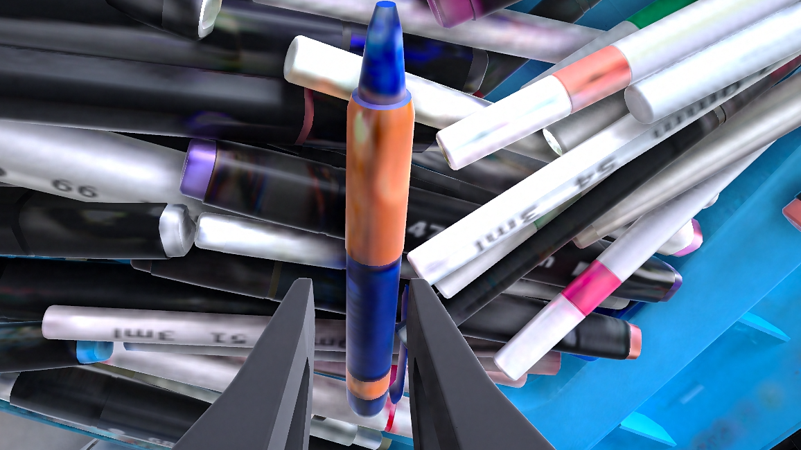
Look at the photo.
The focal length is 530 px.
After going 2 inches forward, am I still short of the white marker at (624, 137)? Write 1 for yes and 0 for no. 0
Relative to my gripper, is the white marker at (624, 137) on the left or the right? right
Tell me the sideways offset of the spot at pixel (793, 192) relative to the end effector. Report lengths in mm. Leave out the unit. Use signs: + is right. +125
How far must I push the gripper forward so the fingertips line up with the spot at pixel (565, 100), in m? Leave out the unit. 0.026
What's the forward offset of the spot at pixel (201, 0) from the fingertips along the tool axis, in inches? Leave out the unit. 0.8
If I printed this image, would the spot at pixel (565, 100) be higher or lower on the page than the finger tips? higher
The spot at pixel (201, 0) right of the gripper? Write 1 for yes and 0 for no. 0
